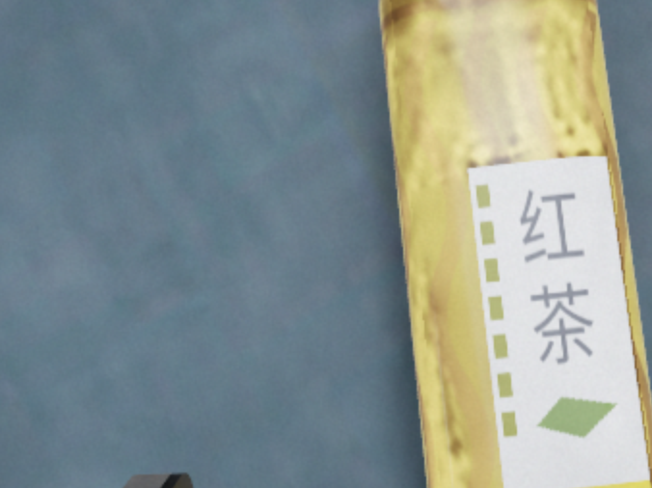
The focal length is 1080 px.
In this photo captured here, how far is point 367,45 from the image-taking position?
1.085 feet

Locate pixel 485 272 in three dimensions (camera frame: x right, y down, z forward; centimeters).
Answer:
(3.8, 0.7, 25.2)

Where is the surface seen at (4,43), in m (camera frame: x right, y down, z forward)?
(-0.096, -0.061, 0.348)

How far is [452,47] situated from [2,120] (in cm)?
14.9

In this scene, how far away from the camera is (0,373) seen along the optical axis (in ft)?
1.067

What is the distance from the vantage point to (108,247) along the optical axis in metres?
0.329

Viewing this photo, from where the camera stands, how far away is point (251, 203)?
0.325 metres

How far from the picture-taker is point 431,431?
0.825ft

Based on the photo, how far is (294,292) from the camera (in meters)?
0.317

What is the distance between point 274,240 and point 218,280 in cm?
2.0

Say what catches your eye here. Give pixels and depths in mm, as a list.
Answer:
- tea bottle (510, 288): 250 mm

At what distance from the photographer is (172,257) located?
1.067 feet

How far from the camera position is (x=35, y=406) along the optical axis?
32.1cm
